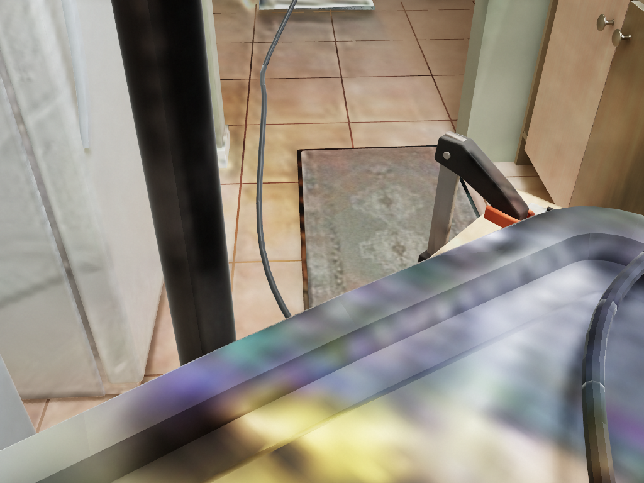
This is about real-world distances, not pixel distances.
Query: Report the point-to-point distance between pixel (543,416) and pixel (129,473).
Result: 104 mm
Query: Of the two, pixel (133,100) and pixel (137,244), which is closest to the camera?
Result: pixel (133,100)
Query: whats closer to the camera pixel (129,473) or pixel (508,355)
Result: pixel (129,473)
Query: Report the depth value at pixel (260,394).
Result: 170 mm
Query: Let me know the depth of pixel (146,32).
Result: 213 mm
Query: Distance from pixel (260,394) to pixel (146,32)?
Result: 124 mm
